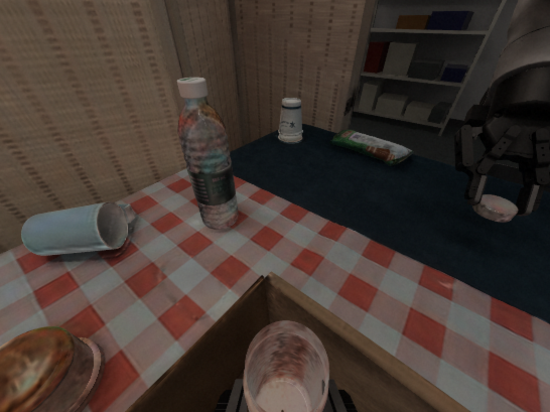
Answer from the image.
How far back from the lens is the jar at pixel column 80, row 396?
about 20.7 centimetres

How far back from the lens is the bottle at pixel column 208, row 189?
about 32.5 centimetres

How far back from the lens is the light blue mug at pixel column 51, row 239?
about 30.4 centimetres

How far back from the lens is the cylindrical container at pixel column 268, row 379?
about 18.7 centimetres

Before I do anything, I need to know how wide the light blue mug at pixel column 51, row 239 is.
about 6.3 centimetres

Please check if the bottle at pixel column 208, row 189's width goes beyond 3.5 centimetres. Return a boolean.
true

